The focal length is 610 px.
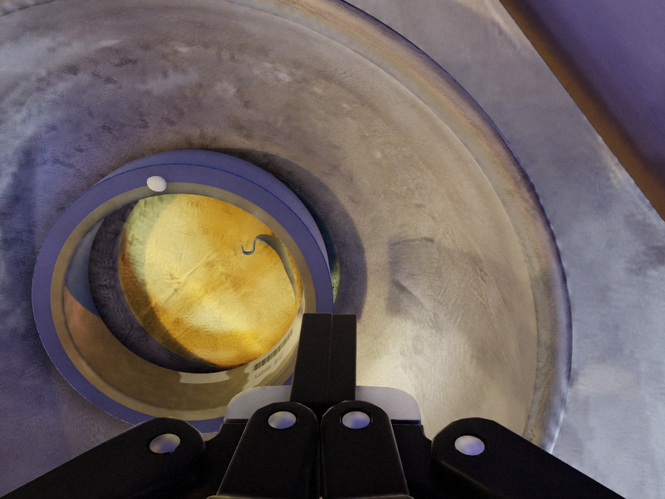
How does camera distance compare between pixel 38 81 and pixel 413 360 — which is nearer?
pixel 38 81

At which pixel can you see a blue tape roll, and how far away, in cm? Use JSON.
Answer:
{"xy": [162, 395], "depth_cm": 21.5}

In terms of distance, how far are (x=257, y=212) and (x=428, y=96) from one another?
7.6 centimetres

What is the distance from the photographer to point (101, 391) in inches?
8.06

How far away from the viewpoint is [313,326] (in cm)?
13.6

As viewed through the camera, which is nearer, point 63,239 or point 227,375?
point 63,239

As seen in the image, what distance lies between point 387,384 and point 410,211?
0.066 m

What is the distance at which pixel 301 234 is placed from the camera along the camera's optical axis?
19.1cm

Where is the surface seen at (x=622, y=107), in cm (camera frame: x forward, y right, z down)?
(22.6, 11.0, -5.4)

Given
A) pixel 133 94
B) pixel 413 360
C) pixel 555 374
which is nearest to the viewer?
pixel 555 374

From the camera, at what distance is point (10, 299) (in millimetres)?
209

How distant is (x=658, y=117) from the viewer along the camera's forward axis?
19.9 centimetres

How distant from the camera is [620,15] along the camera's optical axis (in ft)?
0.532

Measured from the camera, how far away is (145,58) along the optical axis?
6.78 inches

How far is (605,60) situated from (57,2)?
0.167 meters

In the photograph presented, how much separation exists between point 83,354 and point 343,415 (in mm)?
129

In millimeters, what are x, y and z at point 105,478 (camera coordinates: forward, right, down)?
(90, -33, 33)

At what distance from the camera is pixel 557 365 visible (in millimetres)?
150
